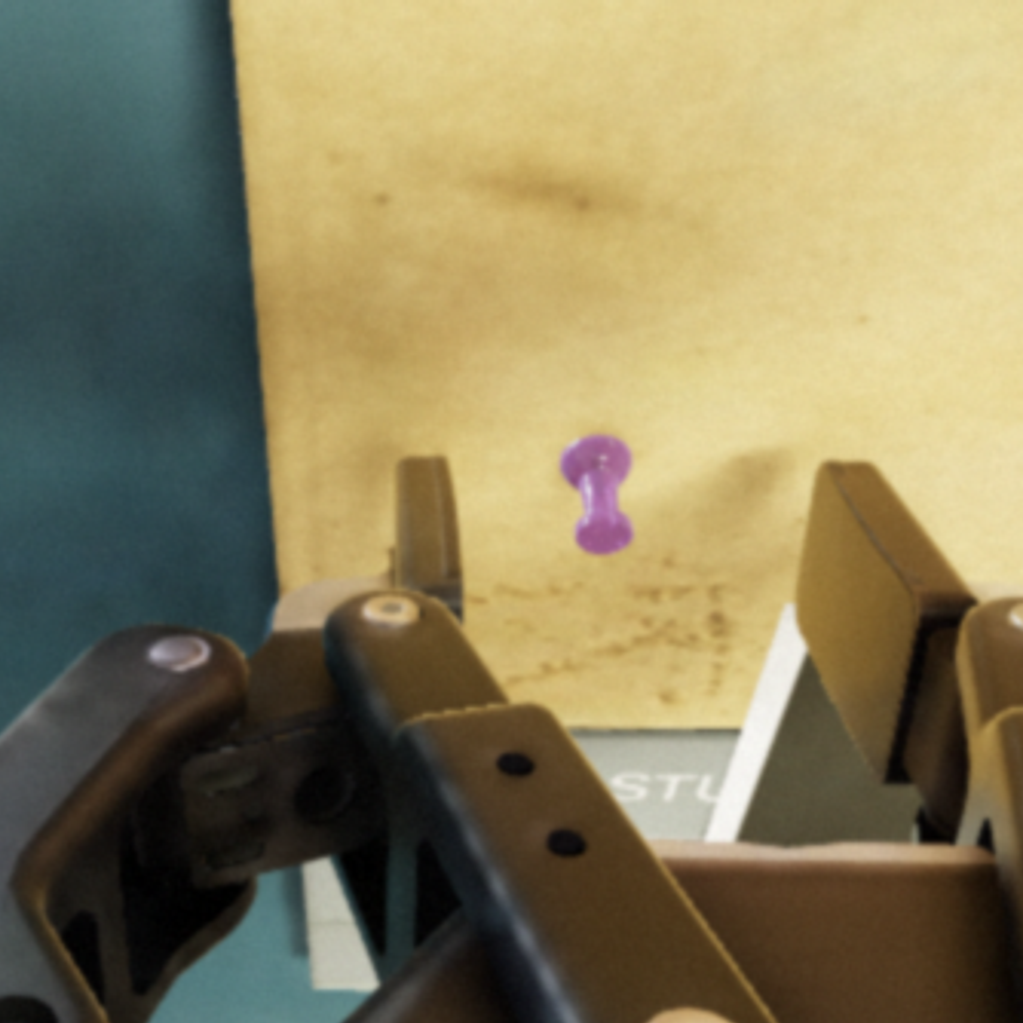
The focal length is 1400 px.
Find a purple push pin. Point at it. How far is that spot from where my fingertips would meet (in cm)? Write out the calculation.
Where the fingertips would meet: pixel (621, 530), depth ≈ 17.0 cm
Purple push pin: pixel (598, 467), depth ≈ 17.3 cm
Forward = object depth - fingertip depth = 17.3 - 17.0 = 0.3 cm
Right of the fingertips ≈ -0.2 cm
Down from the fingertips ≈ -0.8 cm
Total distance = √(forward² + right² + down²) = √(0.3² + (-0.2)² + (-0.8)²) = 0.9 cm
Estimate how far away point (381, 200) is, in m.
0.148
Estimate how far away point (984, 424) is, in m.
0.172
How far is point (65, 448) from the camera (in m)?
0.200
